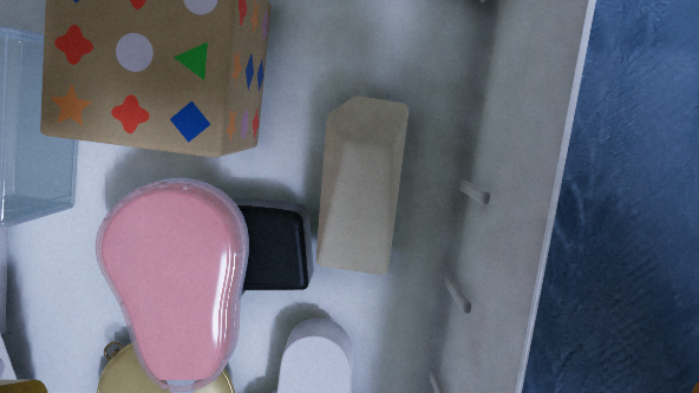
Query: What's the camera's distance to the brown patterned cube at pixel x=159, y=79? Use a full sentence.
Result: The brown patterned cube at pixel x=159, y=79 appears at a camera distance of 17.0 cm.
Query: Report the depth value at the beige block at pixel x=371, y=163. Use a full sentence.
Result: The scene depth at the beige block at pixel x=371, y=163 is 18.2 cm.
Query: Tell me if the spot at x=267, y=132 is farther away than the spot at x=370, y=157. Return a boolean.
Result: true
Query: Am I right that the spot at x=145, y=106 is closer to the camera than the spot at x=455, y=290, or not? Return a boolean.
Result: true
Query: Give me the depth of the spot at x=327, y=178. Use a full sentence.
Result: The photo places the spot at x=327, y=178 at a depth of 19.5 cm.
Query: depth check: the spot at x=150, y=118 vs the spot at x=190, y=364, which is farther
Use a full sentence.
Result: Depth comparison of the spot at x=150, y=118 and the spot at x=190, y=364: the farther is the spot at x=190, y=364.
